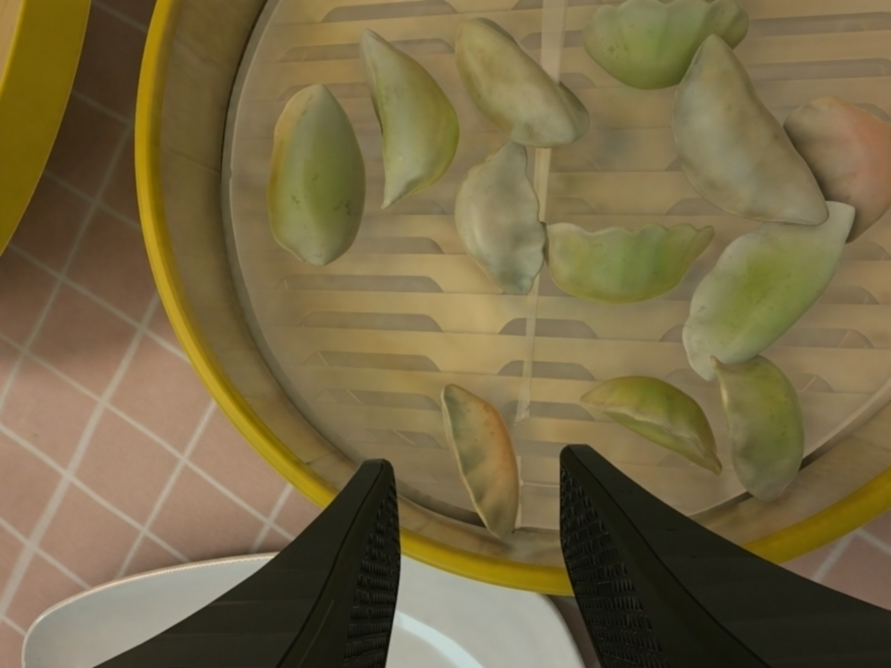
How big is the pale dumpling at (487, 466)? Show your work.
Real size ≈ 4.7 cm
Edge pixels: (462, 386), (509, 534)
Size in the image = √((509 - 462)² + (534 - 386)²) = 155 px
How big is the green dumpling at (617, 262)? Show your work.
Real size ≈ 4.4 cm
Edge pixels: (545, 262), (692, 263)
Size in the image = √((692 - 545)² + (263 - 262)²) = 147 px
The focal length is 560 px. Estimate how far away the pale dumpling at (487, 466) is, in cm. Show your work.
Depth = focal length · real size / size in the image = 560 · 4.7 / 155 = 17.0 cm
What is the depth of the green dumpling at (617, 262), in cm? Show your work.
Depth = focal length · real size / size in the image = 560 · 4.4 / 147 = 16.8 cm
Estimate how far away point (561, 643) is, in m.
0.193
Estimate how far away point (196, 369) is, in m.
0.167
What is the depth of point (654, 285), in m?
0.164
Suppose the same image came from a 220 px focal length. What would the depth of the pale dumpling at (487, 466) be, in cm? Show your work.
Depth = focal length · real size / size in the image = 220 · 4.7 / 155 = 6.7 cm
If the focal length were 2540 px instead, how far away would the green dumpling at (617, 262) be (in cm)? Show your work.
Depth = focal length · real size / size in the image = 2540 · 4.4 / 147 = 76.0 cm
